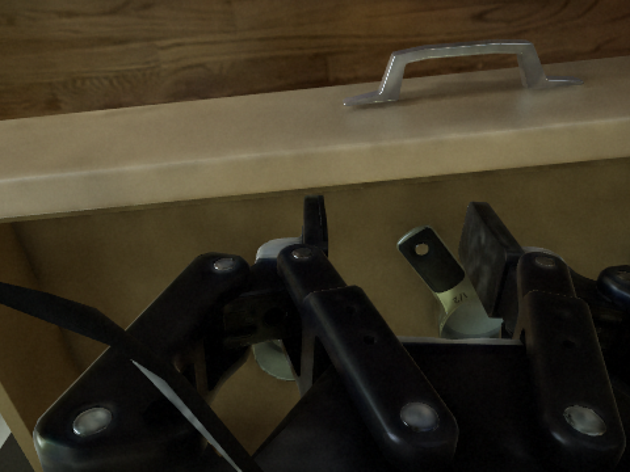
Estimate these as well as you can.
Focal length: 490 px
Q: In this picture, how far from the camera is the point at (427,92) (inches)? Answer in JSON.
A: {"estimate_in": 11.2}
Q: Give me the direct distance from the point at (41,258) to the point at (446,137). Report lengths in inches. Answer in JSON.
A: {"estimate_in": 11.6}
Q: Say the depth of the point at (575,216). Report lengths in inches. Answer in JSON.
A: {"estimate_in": 13.2}
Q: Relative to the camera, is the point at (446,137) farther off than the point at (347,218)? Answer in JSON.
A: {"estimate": false}
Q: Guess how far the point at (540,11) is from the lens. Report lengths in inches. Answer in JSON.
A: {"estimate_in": 38.3}
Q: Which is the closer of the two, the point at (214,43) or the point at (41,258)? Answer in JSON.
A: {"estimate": "point at (41,258)"}
